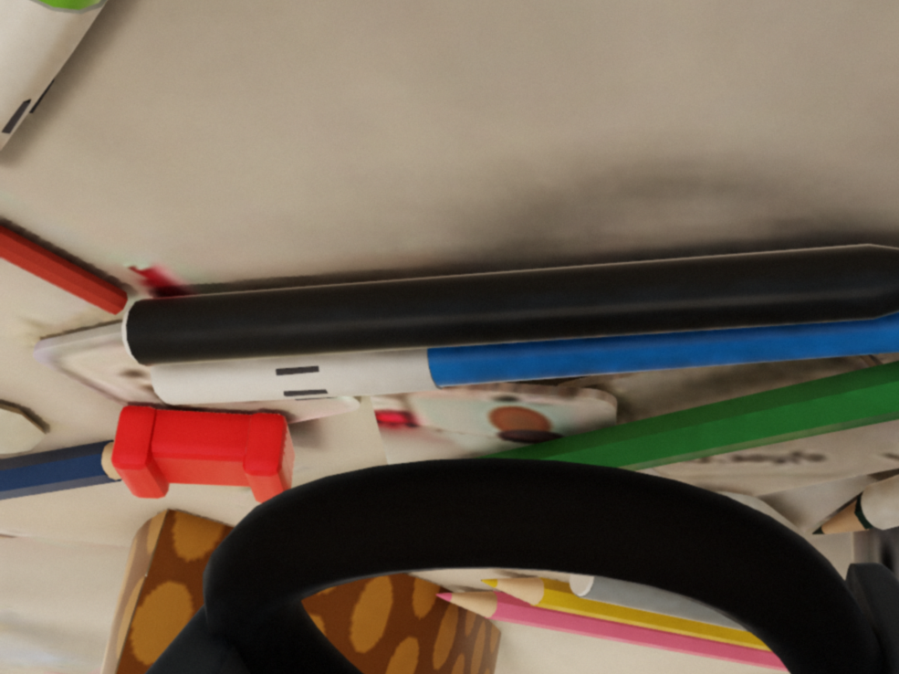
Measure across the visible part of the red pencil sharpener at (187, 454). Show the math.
Actual span ≈ 2.8 cm
Endpoints: (112, 450), (294, 460)
Apparent span = sqrt((294 - 112)^2 + (460 - 450)^2) = 182 px
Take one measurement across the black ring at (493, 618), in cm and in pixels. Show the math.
Actual span ≈ 5.0 cm
Endpoints: (206, 618), (866, 618)
Apparent span = 866 - 206 = 660 px
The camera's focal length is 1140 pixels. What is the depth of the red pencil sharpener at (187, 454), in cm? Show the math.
Depth = focal length * actual span / apparent span = 1140 * 2.8 / 182 = 17.5 cm
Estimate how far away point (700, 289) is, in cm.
13.5
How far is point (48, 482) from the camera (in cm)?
20.6
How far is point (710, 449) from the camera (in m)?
0.164
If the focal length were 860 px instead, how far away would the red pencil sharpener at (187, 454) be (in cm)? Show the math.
Depth = focal length * actual span / apparent span = 860 * 2.8 / 182 = 13.2 cm
